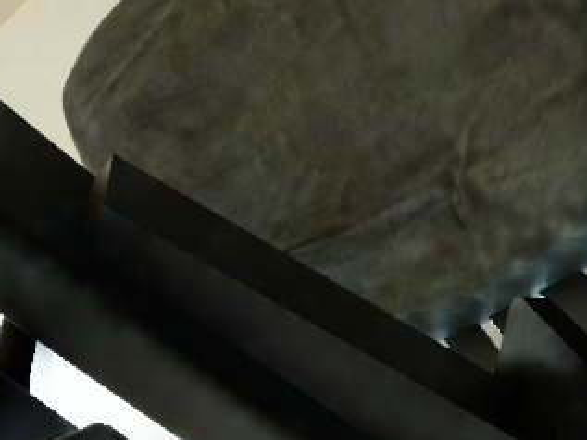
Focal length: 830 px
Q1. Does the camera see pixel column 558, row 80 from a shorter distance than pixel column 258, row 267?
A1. No

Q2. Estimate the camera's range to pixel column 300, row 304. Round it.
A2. 15 cm

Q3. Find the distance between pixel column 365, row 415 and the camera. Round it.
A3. 15 cm

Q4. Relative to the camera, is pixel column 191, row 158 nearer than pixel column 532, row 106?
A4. No

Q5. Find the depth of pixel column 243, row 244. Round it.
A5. 16 cm

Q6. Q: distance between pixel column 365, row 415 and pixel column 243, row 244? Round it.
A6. 4 cm

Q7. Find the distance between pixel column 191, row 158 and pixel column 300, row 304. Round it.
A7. 37 cm

